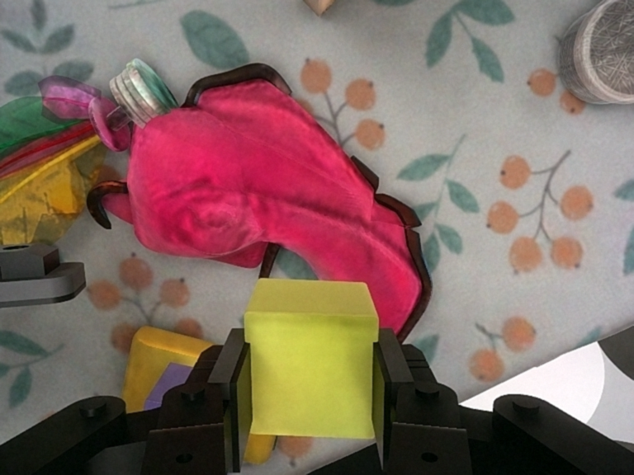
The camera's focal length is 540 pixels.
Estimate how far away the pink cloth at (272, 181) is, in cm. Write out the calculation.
Real span ≈ 17.8 cm
Edges: (133, 129), (420, 236)
Span in pixels = √((420 − 133)² + (236 − 129)²) = 306 px
Depth = focal length × real span / span in pixels = 540 × 17.8 / 306 = 31.4 cm
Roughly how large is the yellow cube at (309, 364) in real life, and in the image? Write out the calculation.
Real span ≈ 4.5 cm
Edges: (307, 436), (313, 280)
Span in pixels = √((313 − 307)² + (436 − 280)²) = 156 px
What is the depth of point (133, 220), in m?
0.333
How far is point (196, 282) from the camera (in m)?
0.345
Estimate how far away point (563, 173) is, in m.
0.330
